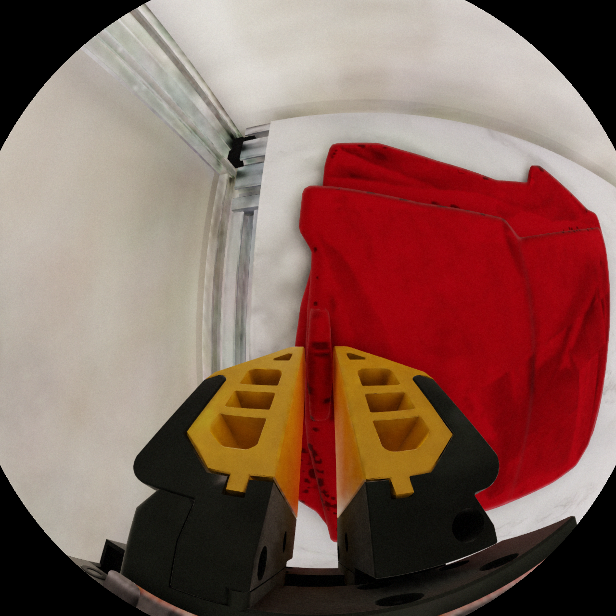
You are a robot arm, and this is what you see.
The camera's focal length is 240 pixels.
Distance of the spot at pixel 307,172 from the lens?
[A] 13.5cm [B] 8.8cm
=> A
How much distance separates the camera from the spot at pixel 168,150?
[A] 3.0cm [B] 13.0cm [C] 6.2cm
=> B
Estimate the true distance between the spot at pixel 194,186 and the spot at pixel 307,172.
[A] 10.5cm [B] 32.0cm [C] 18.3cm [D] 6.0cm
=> A
